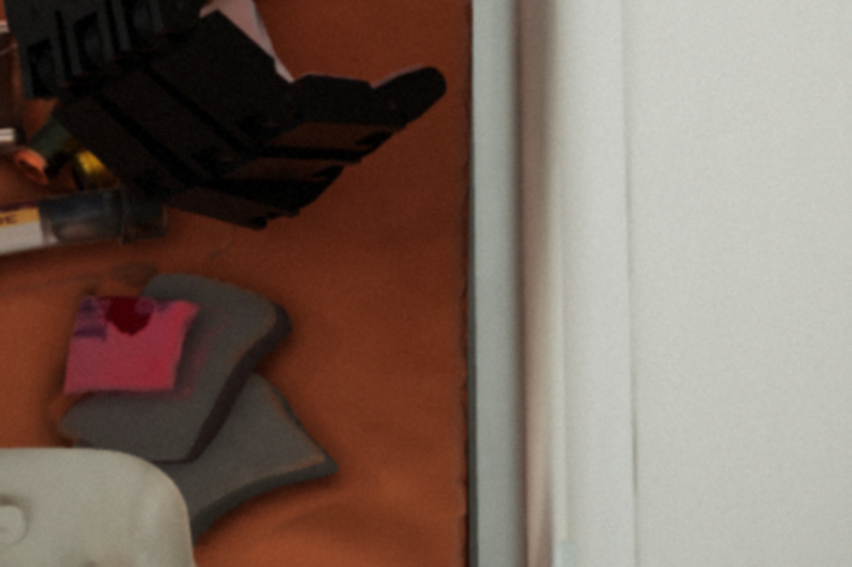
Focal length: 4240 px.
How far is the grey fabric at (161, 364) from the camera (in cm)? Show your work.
True size ≈ 7.9 cm
Edges: (70, 342), (244, 385)
Size in the image = √((244 − 70)² + (385 − 342)²) = 179 px
Depth = focal length × true size ÷ size in the image = 4240 × 7.9 ÷ 179 = 187.1 cm
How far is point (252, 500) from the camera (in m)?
1.830
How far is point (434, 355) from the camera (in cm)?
185.4
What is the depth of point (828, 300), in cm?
64.8
